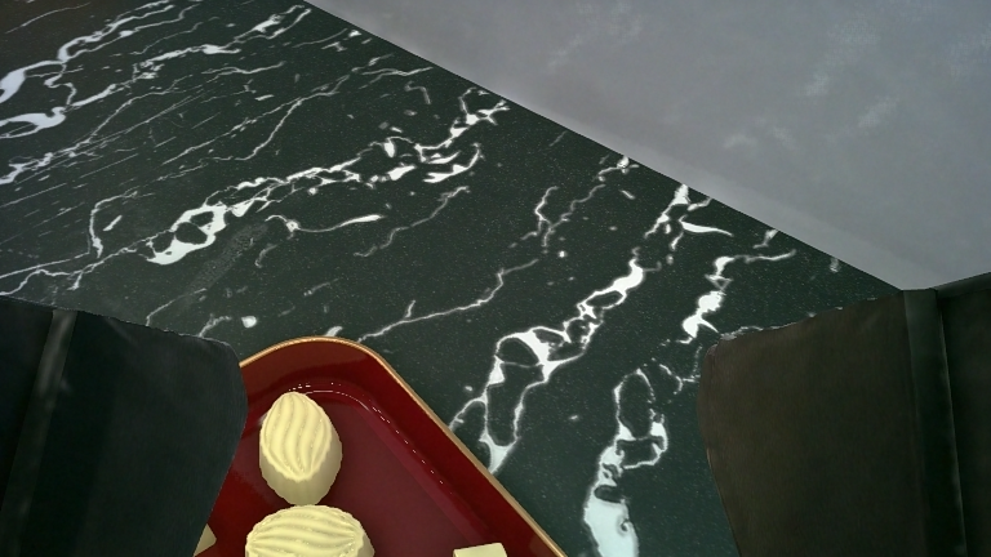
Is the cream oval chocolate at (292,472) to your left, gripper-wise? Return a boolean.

True

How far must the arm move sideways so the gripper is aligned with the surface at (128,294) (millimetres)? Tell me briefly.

Roughly 145 mm to the left for the surface at (128,294).

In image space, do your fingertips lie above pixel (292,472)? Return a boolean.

True.

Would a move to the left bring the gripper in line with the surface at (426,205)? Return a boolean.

True

